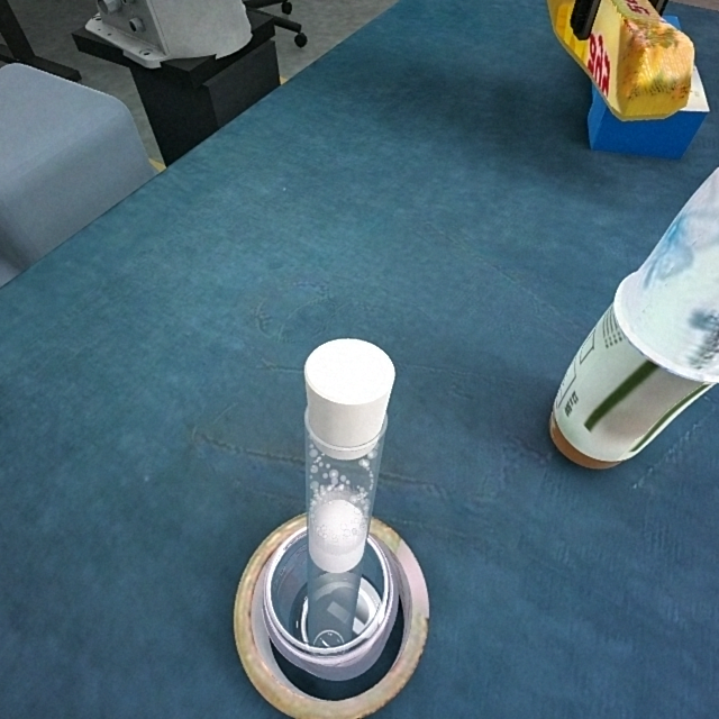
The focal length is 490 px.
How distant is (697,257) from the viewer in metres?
0.195

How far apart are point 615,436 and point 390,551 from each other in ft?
0.456

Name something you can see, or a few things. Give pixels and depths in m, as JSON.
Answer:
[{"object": "bottle", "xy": [612, 376], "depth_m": 0.248}, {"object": "clear tube", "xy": [329, 543], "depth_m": 0.152}]

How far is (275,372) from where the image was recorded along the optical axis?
1.216 ft

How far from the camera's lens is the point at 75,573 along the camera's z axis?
0.291 meters

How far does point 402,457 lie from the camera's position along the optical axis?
33.2 centimetres

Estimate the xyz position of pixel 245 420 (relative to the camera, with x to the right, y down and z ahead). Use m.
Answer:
(-0.080, 0.043, 0.348)

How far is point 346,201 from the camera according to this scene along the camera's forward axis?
0.483m

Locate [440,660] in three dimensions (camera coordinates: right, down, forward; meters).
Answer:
(0.044, 0.162, 0.266)

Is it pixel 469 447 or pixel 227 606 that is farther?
pixel 469 447

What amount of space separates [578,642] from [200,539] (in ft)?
0.732

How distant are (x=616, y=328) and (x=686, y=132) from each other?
1.274 feet

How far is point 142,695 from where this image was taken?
10.14 inches

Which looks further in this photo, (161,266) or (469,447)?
(161,266)

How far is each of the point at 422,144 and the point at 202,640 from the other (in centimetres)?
49.5

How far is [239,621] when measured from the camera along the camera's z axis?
22.9 cm

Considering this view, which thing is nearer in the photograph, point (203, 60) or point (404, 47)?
point (203, 60)

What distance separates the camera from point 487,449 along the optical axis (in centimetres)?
33.5
